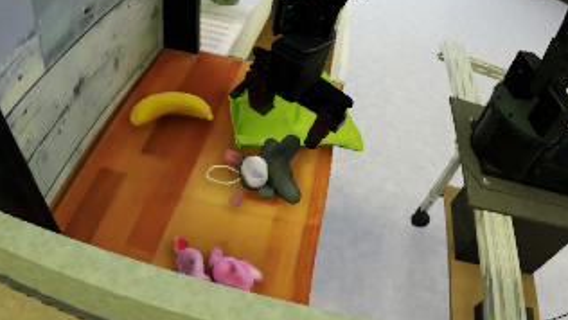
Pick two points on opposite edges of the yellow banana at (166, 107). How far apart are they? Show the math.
True size ≈ 8.1 cm
Opposite edges: (133, 110), (208, 104)
Size in pixels = √((208 - 133)² + (110 - 104)²) = 75 px
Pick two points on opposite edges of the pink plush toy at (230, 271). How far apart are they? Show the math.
True size ≈ 4.1 cm
Opposite edges: (208, 260), (253, 283)
Size in pixels = √((253 - 208)² + (283 - 260)²) = 51 px
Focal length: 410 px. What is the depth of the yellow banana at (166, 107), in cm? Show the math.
Distance = focal length · true size / size in pixels = 410 · 8.1 / 75 = 44.3 cm
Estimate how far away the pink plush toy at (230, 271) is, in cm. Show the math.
Distance = focal length · true size / size in pixels = 410 · 4.1 / 51 = 33.0 cm
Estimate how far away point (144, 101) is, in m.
0.423
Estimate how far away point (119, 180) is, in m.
0.379
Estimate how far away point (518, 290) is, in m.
0.346
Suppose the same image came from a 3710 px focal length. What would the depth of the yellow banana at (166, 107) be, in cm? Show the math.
Distance = focal length · true size / size in pixels = 3710 · 8.1 / 75 = 400.7 cm
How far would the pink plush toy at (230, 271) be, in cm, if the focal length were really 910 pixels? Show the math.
Distance = focal length · true size / size in pixels = 910 · 4.1 / 51 = 73.2 cm
